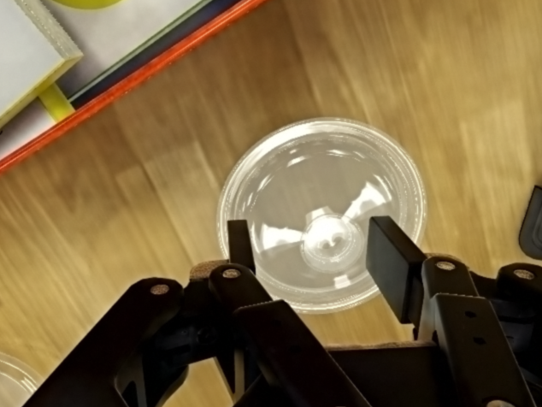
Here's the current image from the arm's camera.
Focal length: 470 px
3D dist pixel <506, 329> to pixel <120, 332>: 100mm
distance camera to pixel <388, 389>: 88mm
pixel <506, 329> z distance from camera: 127mm
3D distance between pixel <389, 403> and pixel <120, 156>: 157mm
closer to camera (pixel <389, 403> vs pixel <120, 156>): Pixel <389, 403>
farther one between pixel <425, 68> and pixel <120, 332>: Pixel <425, 68>
